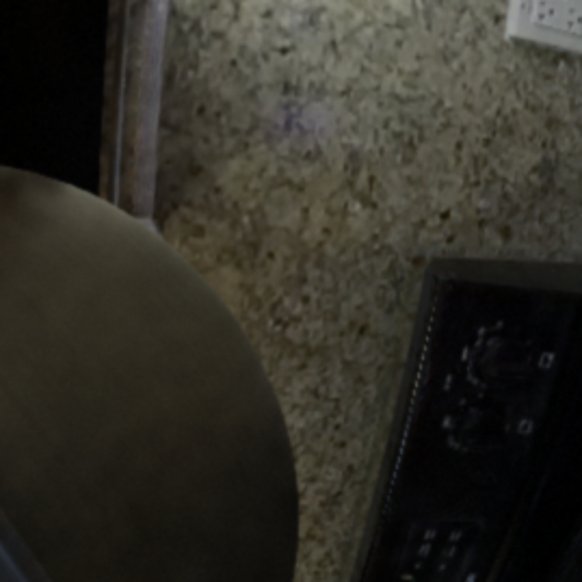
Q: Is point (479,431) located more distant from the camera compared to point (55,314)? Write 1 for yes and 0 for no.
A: 1
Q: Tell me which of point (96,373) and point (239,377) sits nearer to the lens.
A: point (96,373)
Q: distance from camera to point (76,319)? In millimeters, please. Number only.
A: 91
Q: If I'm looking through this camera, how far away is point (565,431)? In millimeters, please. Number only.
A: 684
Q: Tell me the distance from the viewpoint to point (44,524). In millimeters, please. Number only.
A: 61
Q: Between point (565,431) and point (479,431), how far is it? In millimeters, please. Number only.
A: 160
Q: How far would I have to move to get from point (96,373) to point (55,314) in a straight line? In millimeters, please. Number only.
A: 10
